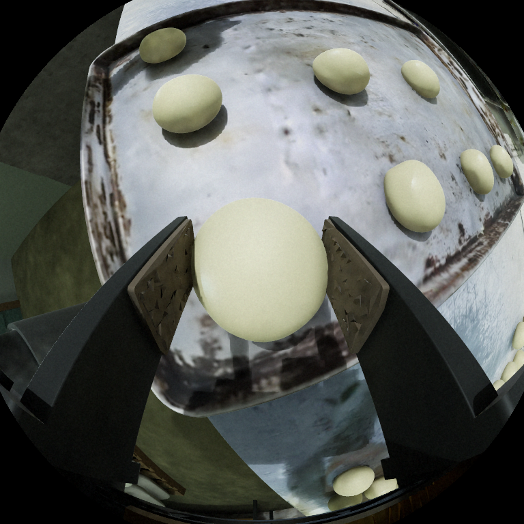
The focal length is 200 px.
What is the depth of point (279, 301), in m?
0.062
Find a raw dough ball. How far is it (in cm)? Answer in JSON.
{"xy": [258, 296], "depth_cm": 6.1}
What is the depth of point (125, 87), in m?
0.132
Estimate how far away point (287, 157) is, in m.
0.137
